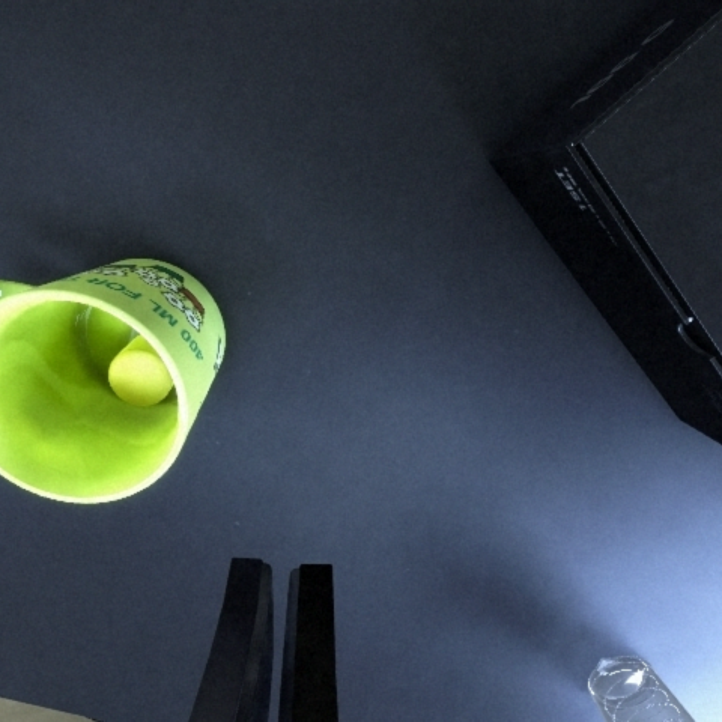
**Question:** In the wrist camera image, what side-to-side and up-down translation aligns the tool tip with pixel x=56, y=94 (m)? A rough figure will do.
**Answer:** Left 0.12 m, up 0.12 m.

**Question:** The black box near x=709, y=399, left of the hand or right of it?
**Answer:** Right.

**Question:** Determine whether the yellow green mug near x=65, y=396 is positioned to the right of the gripper in the frame. Answer yes or no.
**Answer:** No.

**Question:** Hey, is pixel x=74, y=379 within 0.1 m of your fingertips right now? Answer yes or no.
**Answer:** No.

**Question:** What forward distance along the gripper's pointing direction separates the fingertips from the black box near x=709, y=399 (m)? A rough figure will do.
**Answer:** About 0.14 m.

**Question:** How much should the claw move across and up or down to aim at pixel x=585, y=140 (m)? A rough figure will do.
**Answer:** Right 0.10 m, up 0.09 m.

**Question:** how much further forward from the fingertips to the yellow green mug near x=65, y=396
[m] A rough figure will do.
**Answer:** About 0.15 m.

